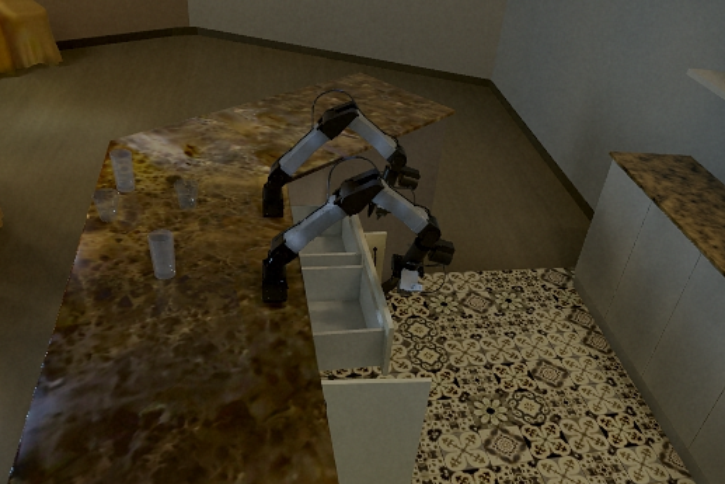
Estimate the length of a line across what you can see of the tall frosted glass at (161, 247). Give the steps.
Real size ≈ 14.0 cm
Opposite edges: (160, 230), (163, 278)
Size in the image = √((163 - 160)² + (278 - 230)²) = 48 px
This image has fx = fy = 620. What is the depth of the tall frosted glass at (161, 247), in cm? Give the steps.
Distance = focal length · real size / size in the image = 620 · 14.0 / 48 = 180.8 cm
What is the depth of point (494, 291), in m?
3.725
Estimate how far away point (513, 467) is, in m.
2.701
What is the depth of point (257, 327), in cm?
171.0
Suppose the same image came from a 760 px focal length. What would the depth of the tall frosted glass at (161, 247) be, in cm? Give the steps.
Distance = focal length · real size / size in the image = 760 · 14.0 / 48 = 221.7 cm
